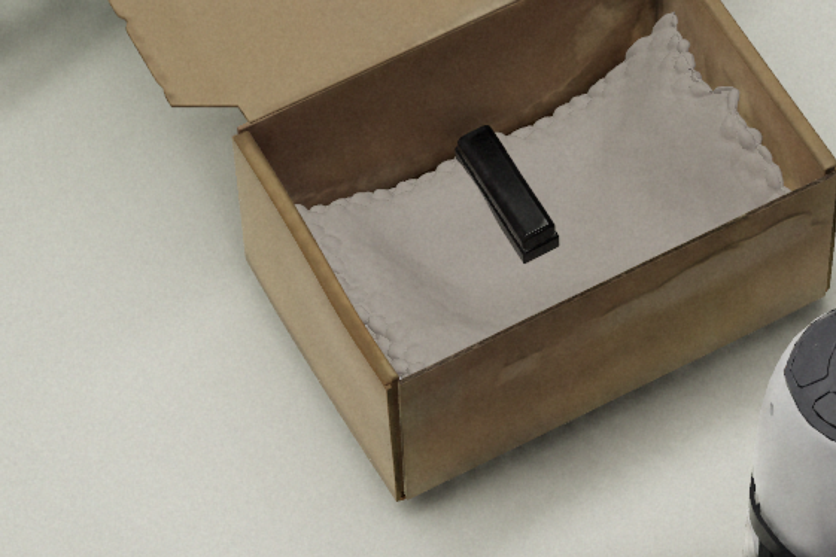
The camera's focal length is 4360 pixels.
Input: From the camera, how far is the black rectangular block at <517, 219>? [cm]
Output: 207
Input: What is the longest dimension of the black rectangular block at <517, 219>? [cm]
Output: 7
